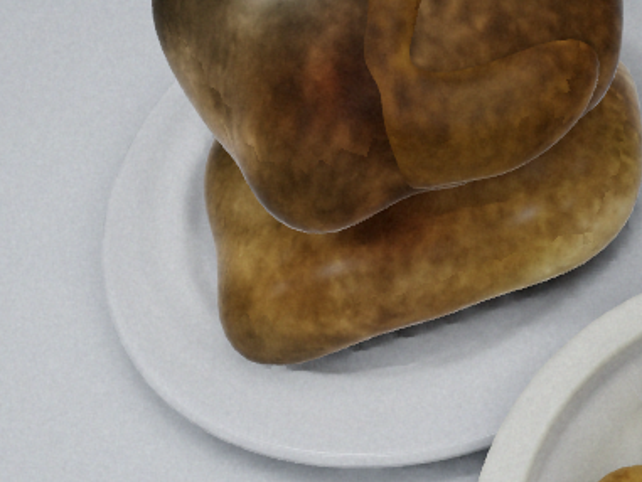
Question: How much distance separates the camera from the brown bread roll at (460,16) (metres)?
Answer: 0.221 metres.

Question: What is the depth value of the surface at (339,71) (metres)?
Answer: 0.221 metres.

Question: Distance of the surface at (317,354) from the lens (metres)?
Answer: 0.266 metres.

